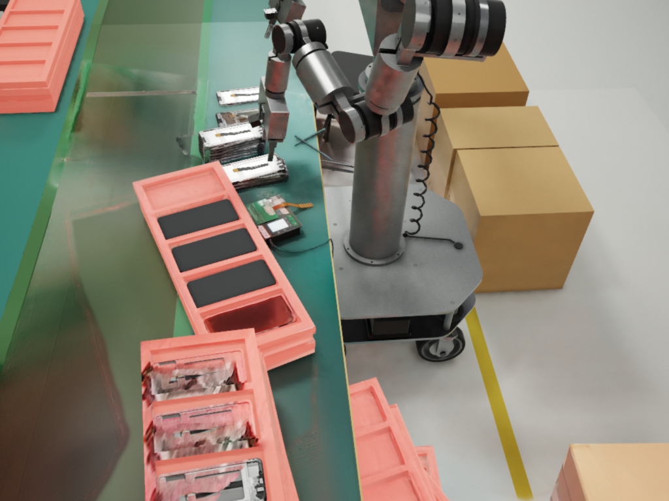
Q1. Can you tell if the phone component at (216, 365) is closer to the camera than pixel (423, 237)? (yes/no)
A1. yes

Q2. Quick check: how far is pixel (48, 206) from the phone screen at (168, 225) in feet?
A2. roughly 1.2 ft

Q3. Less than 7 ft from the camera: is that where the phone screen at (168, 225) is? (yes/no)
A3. yes

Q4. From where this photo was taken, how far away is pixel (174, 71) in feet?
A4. roughly 6.8 ft

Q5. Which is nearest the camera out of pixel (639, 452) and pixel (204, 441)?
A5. pixel (204, 441)

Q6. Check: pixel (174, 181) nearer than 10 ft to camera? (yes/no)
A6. yes

